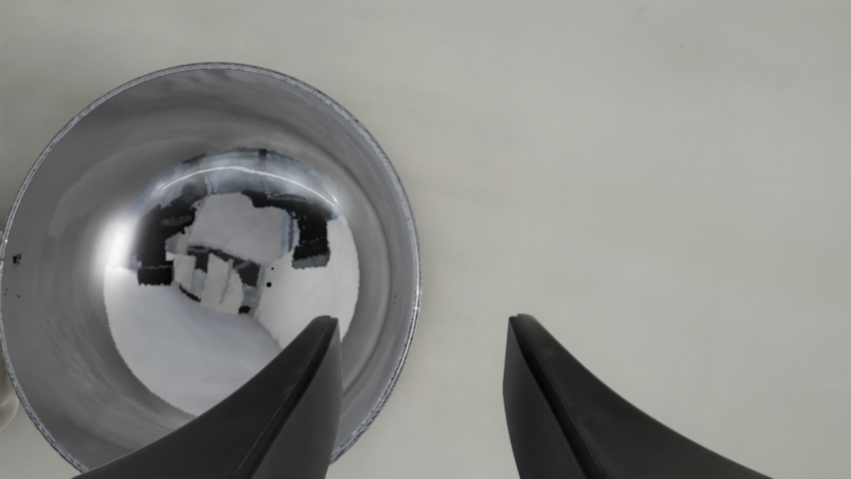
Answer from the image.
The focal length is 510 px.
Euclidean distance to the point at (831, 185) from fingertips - 190 mm
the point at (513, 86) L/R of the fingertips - Right
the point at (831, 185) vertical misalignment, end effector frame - 10 mm up
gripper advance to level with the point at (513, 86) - 131 mm
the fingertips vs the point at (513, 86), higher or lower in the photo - Lower
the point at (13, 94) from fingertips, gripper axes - 204 mm to the left / 38 mm up / 157 mm forward
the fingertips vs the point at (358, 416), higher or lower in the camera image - Higher
